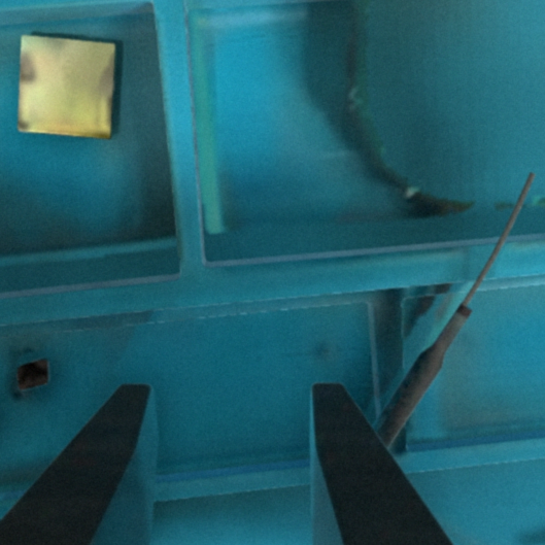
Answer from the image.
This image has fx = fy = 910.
please estimate depth for the small gold square component at pixel (75,97)
Measure in inches.
Answer: 5.7 inches
How much distance separates the camera from the spot at (514,492), in inches?
Answer: 6.2 inches
Between the spot at (514,492) and the spot at (534,407), what's the distance, in inches?
Answer: 0.6 inches
Give me the range from the camera to the spot at (71,344). Measure in inches.
Answer: 5.9 inches
Between the spot at (71,344) and the small gold square component at pixel (75,97), what's the distance, in inches?
Answer: 1.6 inches
The spot at (326,144) from the spot at (202,510), distance, in inches?
Answer: 2.6 inches
